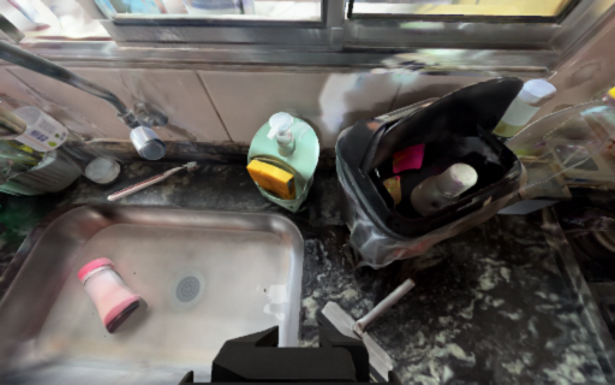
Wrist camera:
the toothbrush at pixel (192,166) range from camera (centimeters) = 48.8
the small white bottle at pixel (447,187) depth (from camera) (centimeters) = 25.2
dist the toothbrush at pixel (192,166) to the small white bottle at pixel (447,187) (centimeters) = 49.4
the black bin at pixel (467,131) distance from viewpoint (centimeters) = 27.1
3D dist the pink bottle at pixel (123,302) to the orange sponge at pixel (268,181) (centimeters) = 41.4
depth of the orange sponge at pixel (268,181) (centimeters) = 36.3
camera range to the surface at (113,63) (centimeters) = 31.2
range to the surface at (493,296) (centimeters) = 37.5
